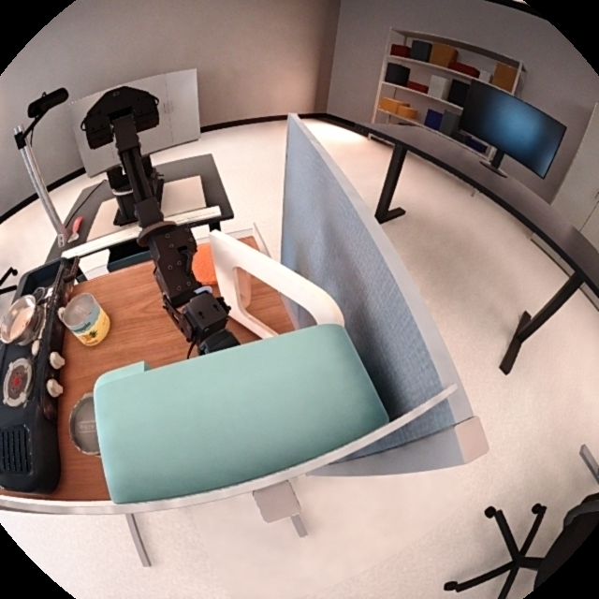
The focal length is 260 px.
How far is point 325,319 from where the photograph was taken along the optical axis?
0.231 metres

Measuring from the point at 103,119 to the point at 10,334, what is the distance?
1.249 ft

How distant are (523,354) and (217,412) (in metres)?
1.784

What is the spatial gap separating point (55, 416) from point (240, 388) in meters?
0.336

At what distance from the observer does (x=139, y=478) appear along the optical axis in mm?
112

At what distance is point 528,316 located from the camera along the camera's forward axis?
130.5 cm

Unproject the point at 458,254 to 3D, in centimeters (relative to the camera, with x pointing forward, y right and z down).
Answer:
(168.2, 120.5, -34.5)

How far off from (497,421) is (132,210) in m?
1.627

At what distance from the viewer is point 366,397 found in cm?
16.7

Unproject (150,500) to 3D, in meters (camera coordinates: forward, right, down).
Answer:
(0.106, -0.093, 0.124)

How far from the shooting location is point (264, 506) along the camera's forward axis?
0.312ft

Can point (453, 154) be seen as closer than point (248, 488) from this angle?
No

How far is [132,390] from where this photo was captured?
14.9cm

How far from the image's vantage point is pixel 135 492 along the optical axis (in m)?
0.105

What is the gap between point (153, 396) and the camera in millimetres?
149

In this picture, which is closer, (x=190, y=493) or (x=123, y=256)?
(x=190, y=493)

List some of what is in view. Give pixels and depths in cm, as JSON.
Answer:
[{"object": "pot", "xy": [30, 309], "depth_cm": 27.6}]

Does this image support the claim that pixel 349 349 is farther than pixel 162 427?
Yes
